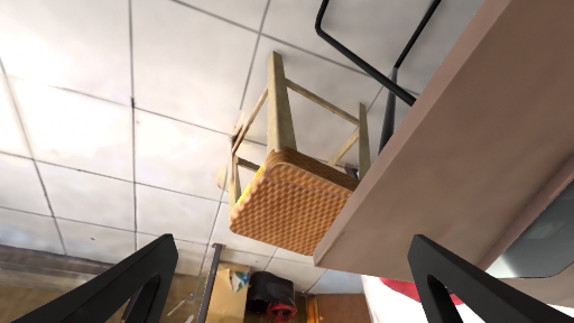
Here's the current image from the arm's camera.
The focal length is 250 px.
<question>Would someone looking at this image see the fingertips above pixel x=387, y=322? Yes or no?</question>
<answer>yes</answer>
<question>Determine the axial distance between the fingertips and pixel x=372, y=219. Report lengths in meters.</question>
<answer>approx. 0.078 m</answer>
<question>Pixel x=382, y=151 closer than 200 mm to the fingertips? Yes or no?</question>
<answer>yes</answer>
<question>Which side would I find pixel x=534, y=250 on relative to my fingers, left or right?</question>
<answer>right</answer>
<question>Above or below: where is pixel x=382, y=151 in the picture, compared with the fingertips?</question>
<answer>above</answer>
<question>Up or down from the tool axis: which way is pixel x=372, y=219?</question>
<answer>down</answer>
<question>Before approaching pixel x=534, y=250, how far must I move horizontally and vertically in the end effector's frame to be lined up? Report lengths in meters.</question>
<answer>right by 0.211 m and down by 0.089 m</answer>
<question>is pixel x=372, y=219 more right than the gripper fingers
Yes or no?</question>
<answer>yes</answer>
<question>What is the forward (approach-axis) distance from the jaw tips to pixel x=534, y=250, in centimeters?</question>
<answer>approx. 7.7 cm</answer>
